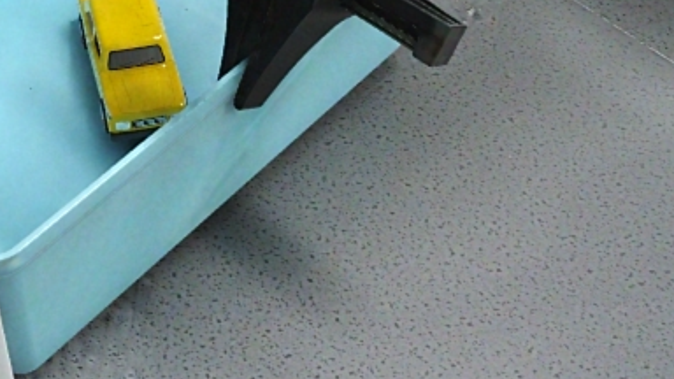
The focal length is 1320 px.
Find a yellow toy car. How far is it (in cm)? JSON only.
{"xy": [127, 106], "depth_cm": 66.5}
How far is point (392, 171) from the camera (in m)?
0.70
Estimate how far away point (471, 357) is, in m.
0.63
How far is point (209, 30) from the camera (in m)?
0.74
